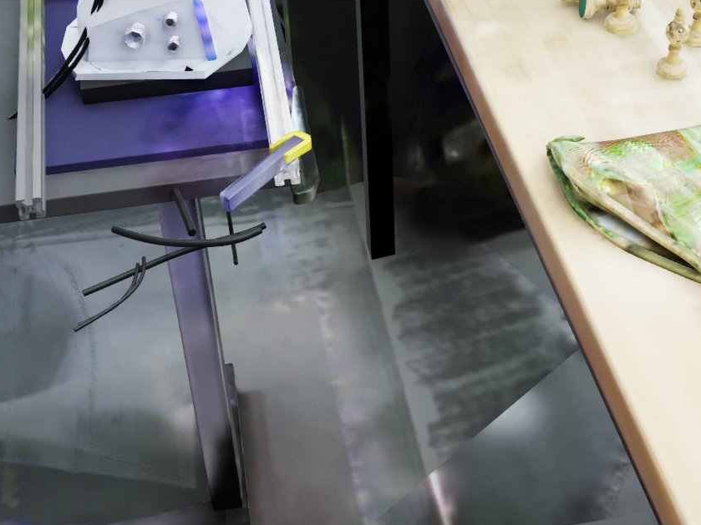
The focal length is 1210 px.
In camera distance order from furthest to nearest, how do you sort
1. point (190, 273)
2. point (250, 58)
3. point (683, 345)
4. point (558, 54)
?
point (190, 273) → point (250, 58) → point (558, 54) → point (683, 345)

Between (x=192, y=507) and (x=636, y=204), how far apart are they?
1159 millimetres

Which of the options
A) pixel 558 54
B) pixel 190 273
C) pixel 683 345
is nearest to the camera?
pixel 683 345

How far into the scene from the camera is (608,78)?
3.706 feet

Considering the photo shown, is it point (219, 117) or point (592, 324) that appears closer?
point (592, 324)

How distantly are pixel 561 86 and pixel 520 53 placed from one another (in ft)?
0.221

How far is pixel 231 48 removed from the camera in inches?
53.90

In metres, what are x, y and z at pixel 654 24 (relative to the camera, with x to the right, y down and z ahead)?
(0.302, -0.237, 1.198)

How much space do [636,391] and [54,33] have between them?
92.3 centimetres

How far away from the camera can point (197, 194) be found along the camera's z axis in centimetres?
127.5

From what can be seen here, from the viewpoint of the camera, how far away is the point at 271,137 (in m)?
1.241

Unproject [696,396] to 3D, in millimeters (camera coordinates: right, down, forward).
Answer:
(237, 91, 829)

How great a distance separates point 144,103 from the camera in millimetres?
1351

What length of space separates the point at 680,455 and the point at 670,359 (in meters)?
0.087

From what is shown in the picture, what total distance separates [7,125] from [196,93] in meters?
0.213

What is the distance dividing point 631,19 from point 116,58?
56.6 cm

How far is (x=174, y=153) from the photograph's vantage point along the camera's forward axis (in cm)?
128.6

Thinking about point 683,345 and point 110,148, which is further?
point 110,148

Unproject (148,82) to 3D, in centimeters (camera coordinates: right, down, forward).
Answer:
(-22.6, -20.1, 134.8)

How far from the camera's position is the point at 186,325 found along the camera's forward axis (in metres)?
1.626

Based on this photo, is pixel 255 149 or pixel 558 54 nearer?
pixel 558 54

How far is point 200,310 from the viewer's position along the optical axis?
1.610m

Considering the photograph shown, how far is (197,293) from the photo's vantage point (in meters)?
1.589
